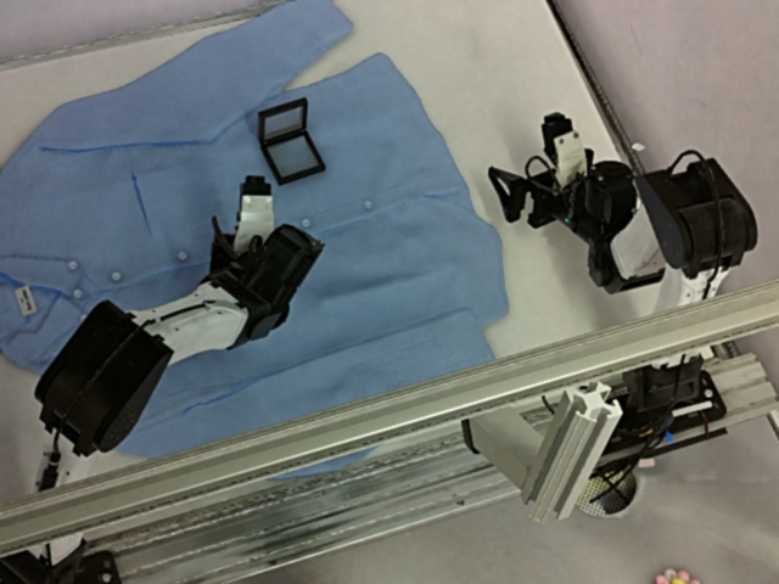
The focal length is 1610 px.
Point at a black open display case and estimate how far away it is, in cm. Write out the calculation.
Pixel: (279, 132)
Edge pixels: (277, 106), (302, 178)
Apparent size = √((302 - 277)² + (178 - 106)²) = 76 px
Actual size ≈ 10.7 cm
Distance from the camera = focal length · actual size / apparent size = 1610 · 10.7 / 76 = 226.7 cm
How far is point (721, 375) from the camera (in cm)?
211.8
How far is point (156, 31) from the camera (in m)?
2.357
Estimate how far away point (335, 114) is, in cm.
227.2
